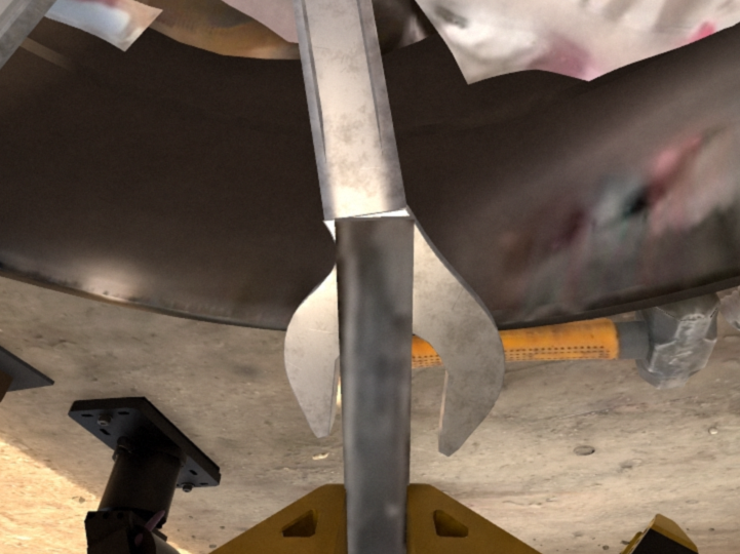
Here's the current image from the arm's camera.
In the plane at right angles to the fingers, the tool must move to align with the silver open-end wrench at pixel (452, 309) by 17 millimetres to the right and 15 millimetres up.
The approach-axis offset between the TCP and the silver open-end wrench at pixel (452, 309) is 37 millimetres.
